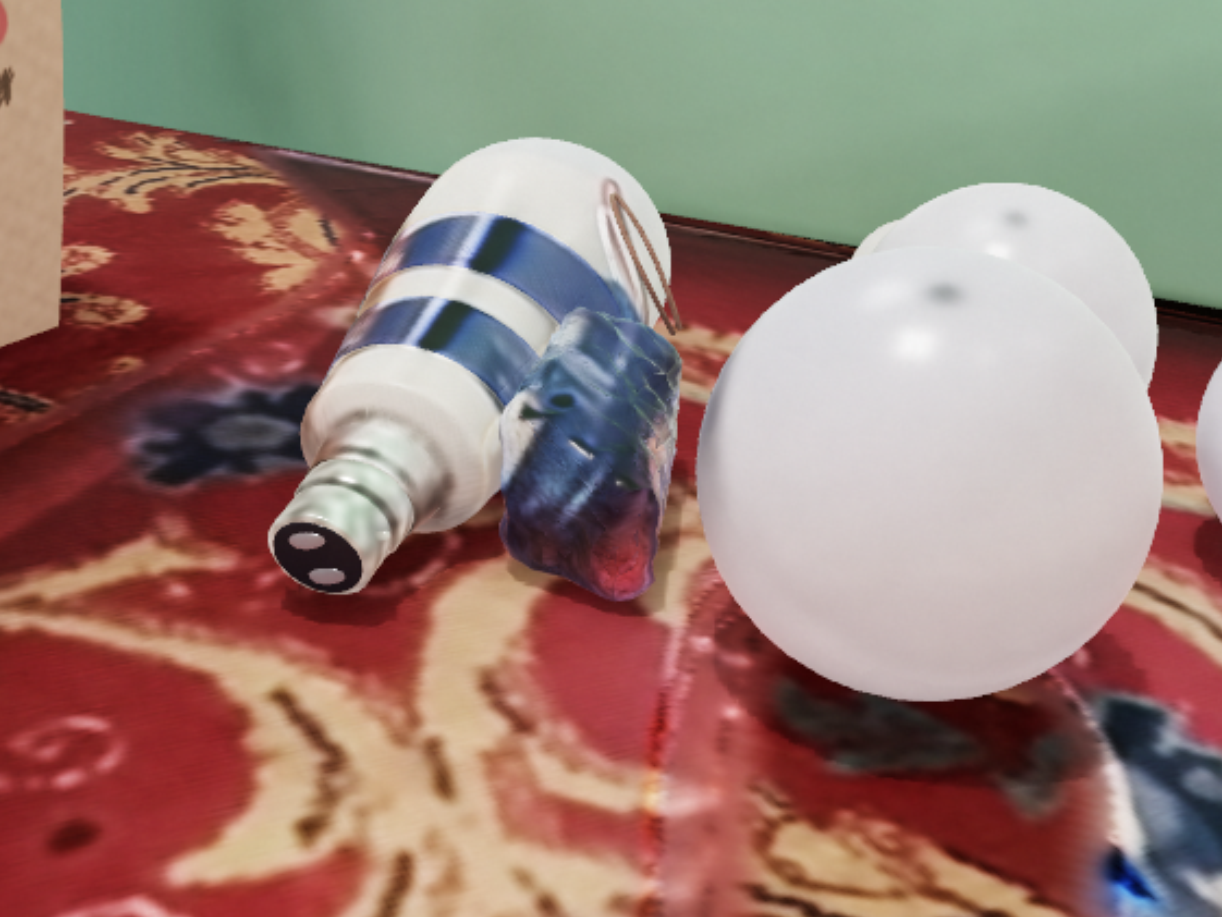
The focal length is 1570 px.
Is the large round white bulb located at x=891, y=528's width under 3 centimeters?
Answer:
nope
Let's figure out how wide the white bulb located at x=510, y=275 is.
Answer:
7.4 centimeters
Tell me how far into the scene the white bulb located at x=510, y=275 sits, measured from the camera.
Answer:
34.4 centimeters
